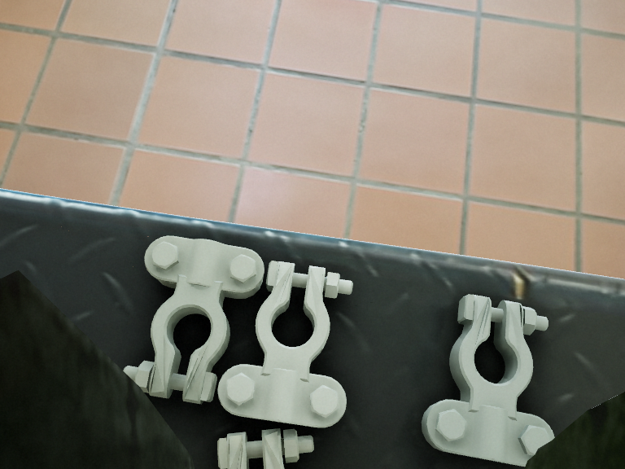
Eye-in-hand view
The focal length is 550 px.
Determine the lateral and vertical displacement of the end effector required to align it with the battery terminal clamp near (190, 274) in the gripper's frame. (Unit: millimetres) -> left: 53 mm and down: 13 mm
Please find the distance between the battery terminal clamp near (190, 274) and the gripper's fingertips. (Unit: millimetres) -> approximately 150 mm
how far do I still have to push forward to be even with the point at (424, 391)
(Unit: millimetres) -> approximately 136 mm
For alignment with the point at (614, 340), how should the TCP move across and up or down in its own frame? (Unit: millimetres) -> right: 120 mm and down: 44 mm
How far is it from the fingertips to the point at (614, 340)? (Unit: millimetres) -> approximately 197 mm
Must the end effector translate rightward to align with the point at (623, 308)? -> yes
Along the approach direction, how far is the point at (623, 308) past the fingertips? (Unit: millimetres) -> approximately 157 mm
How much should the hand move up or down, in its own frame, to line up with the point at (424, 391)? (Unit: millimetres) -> down: 60 mm
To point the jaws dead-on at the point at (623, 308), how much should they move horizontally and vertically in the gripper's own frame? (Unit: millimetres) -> right: 127 mm and down: 32 mm
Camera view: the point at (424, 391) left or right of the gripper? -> right
